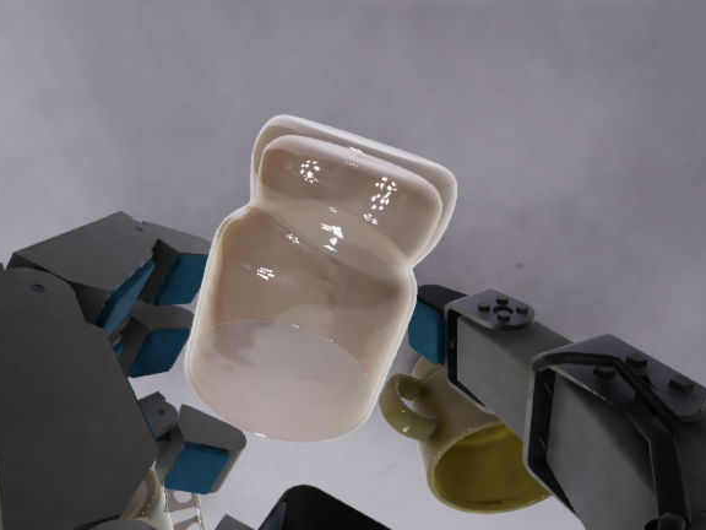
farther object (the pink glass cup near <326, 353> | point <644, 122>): Point <644, 122>.
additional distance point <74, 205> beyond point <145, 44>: 3.2 cm.
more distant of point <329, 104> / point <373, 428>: Point <373, 428>.
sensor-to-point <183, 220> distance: 22.2 cm.
